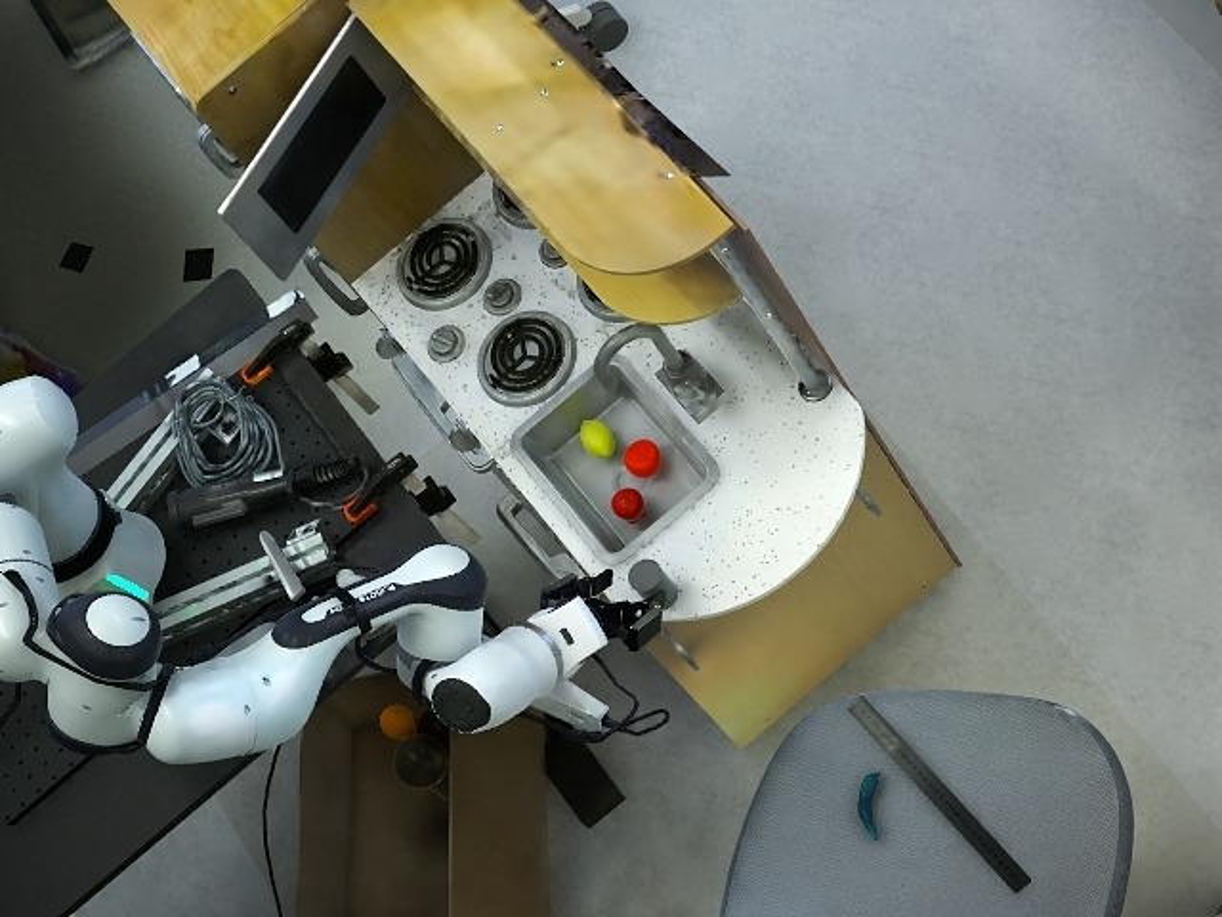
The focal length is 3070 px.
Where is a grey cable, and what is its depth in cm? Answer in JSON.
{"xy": [184, 405], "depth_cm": 385.2}
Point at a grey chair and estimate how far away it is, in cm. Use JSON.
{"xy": [1072, 780], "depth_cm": 354.1}
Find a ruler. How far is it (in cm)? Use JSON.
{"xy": [965, 818], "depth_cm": 356.4}
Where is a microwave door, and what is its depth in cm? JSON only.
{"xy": [277, 224], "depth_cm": 377.8}
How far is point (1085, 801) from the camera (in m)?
3.52
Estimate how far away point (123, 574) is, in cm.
368.8
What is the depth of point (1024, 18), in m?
4.59
